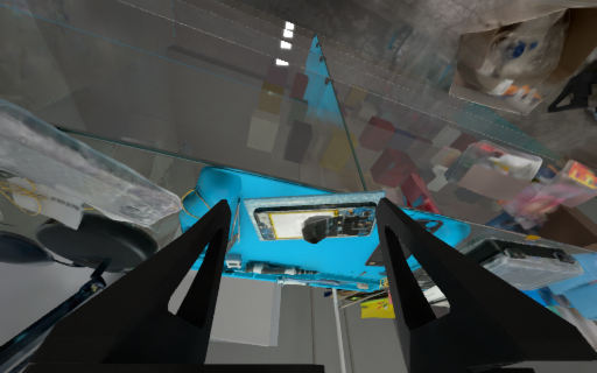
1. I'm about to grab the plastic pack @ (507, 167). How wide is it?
14 cm.
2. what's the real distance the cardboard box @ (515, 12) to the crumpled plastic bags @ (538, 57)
32 cm.
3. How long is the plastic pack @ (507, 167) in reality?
20 cm.
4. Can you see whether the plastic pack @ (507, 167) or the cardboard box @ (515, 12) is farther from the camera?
The cardboard box.
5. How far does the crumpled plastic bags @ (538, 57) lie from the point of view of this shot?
111 cm.
